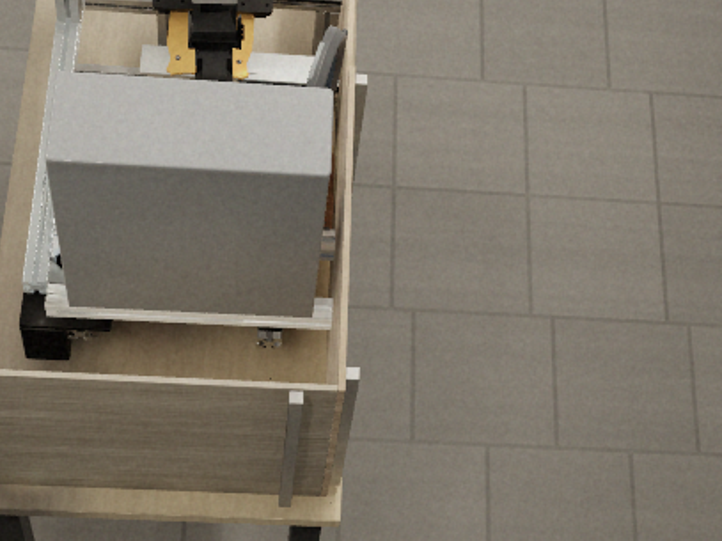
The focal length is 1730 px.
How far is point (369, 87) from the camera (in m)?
4.019
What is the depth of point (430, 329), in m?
3.725
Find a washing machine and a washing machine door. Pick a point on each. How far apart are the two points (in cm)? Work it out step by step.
Washing machine: pixel (219, 203), depth ≈ 238.4 cm
Washing machine door: pixel (323, 75), depth ≈ 257.8 cm
Difference in the image plane ≈ 22.7 cm
Depth difference = 257.8 − 238.4 = 19.4 cm
Total distance = √(difference in the image plane² + depth difference²) = √(22.7² + 19.4²) = 29.9 cm
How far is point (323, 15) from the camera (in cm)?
299.9
